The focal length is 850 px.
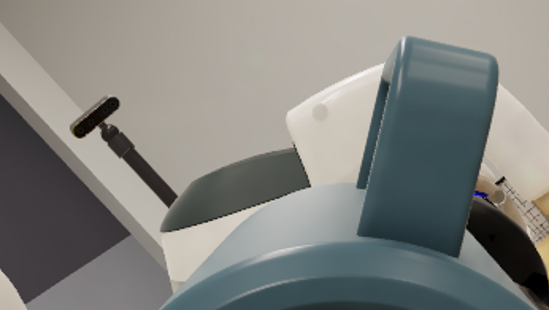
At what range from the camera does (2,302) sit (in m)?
0.524

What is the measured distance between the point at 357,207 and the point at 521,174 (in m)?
0.820

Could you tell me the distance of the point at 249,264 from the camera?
0.114 metres

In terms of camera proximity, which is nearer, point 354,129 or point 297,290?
point 297,290

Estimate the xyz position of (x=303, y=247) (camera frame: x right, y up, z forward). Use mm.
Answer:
(4, -12, 114)

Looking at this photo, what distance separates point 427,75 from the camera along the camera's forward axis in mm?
118

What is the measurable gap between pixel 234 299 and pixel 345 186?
84mm

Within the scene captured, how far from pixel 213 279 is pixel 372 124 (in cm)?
8.1

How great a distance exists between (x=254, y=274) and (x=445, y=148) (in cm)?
3.1

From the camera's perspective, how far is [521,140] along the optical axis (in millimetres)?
923

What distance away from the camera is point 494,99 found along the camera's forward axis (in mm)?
117

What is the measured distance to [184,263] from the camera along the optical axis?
1.413 feet

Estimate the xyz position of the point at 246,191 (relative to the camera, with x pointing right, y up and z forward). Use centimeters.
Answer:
(-1.4, -1.8, 42.4)

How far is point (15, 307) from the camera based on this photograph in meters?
0.532

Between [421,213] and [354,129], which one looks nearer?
[421,213]

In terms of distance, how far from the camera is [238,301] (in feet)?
0.364

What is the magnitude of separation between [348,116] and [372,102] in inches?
0.45

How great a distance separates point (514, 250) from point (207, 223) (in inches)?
6.77

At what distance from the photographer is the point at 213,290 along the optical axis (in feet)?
0.373

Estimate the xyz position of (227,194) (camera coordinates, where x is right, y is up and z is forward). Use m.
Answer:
(-0.023, -0.020, 0.425)
